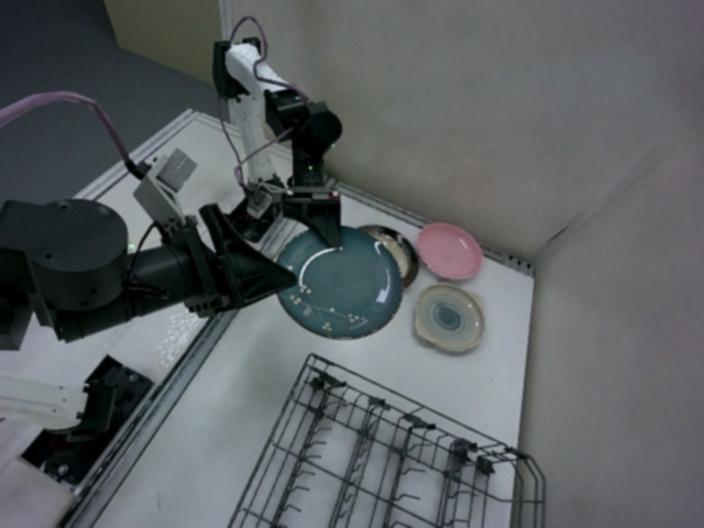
### how far apart the grey wire dish rack at (485, 463) and the teal plate at (341, 298)
48.6 cm.

### Estimate the camera's range to the teal plate at (341, 298).
56.8 cm.

### Need depth of the grey wire dish rack at (485, 463) from the camera.
73.3 cm.

### Would point (165, 175) be farther from the viewpoint than the beige shallow dish at (454, 307)? Return a boolean.
False

### dist the beige shallow dish at (454, 307) to point (87, 218)?
87.3 cm.

### Give the depth of the pink dish at (454, 248) relative to the camera.
107.8 cm.

### camera to point (242, 347) distance pls
78.4 cm.

### Estimate depth: point (36, 480).
57.2 cm.

